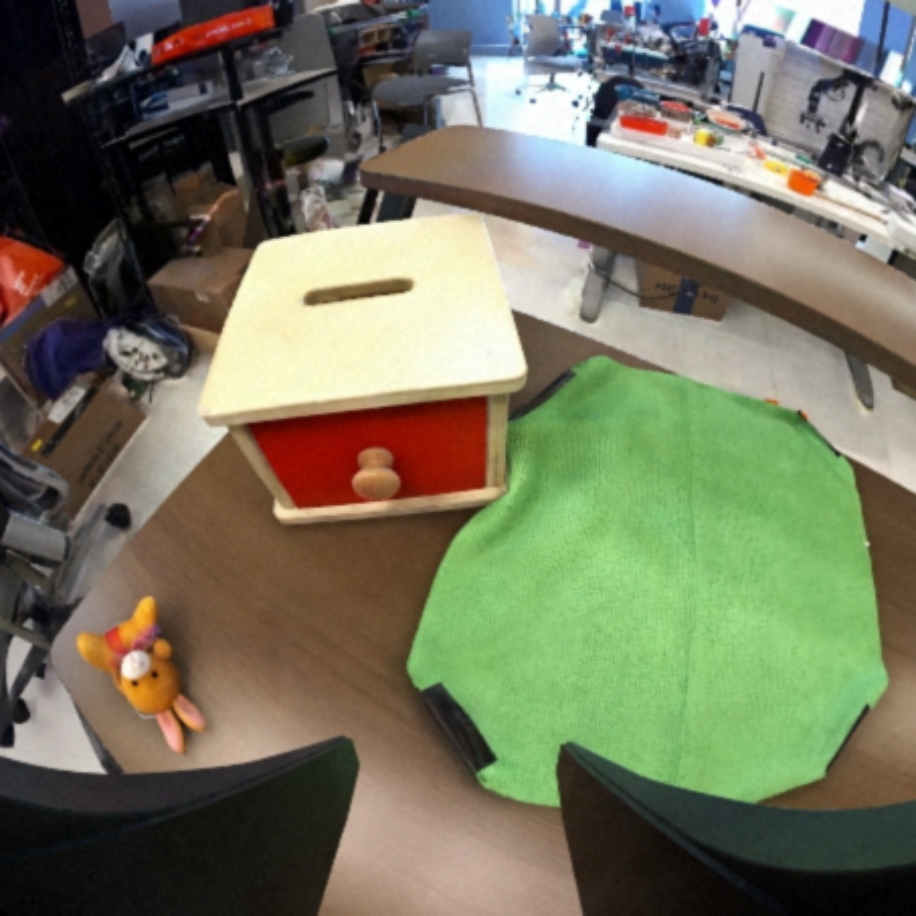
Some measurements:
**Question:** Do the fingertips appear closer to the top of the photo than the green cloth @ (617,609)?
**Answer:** No.

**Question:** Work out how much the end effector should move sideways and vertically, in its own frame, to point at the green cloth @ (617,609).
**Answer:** The in-plane displacement from the gripper axis to the green cloth @ (617,609) amounts to 7.9 cm right and 6.5 cm down.

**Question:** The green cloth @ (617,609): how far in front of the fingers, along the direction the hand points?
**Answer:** In the pointing direction, the distance still to close between the jaws and the green cloth is 13.8 cm.

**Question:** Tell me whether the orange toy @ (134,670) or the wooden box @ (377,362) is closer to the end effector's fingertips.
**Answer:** Comparing distances from the fingertips to the orange toy @ (134,670) and to the wooden box @ (377,362), the shorter one belongs to the wooden box.

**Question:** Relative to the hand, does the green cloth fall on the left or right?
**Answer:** With the gripper as reference, the green cloth sits to the right.

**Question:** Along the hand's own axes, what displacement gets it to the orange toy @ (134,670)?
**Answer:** The hand-frame displacement from the fingertips to the orange toy @ (134,670) is 17.6 cm left, 7.5 cm down and 7.2 cm forward.

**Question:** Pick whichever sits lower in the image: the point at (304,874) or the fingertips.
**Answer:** In the image, the point at (304,874) appears lower than the fingertips.

